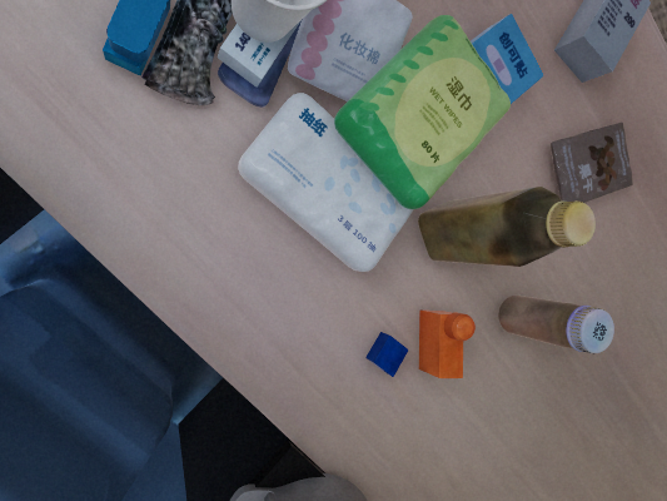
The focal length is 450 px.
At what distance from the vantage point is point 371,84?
1.219 feet

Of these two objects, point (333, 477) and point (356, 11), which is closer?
point (356, 11)

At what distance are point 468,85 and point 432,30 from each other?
0.06 meters

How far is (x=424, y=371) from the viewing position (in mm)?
462

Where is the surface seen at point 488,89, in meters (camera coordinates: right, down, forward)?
(0.139, -0.144, 0.403)

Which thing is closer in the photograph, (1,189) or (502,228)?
(502,228)

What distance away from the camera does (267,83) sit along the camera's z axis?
401mm

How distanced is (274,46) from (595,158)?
398 mm

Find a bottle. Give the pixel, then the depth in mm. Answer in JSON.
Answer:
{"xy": [484, 232], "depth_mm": 376}

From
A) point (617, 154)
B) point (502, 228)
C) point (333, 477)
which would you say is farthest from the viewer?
point (617, 154)

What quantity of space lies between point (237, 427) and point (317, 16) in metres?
0.46

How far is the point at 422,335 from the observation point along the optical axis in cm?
46.7

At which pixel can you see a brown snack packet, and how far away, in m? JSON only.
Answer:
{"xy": [593, 158], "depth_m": 0.535}

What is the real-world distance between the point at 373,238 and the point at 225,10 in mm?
231

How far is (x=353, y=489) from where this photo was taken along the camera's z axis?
433 mm

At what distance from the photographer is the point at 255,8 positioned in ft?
1.04

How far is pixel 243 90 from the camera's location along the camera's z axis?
393 millimetres

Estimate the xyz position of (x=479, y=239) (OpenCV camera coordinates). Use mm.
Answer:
(126, -9, 386)

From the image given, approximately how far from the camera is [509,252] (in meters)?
0.36
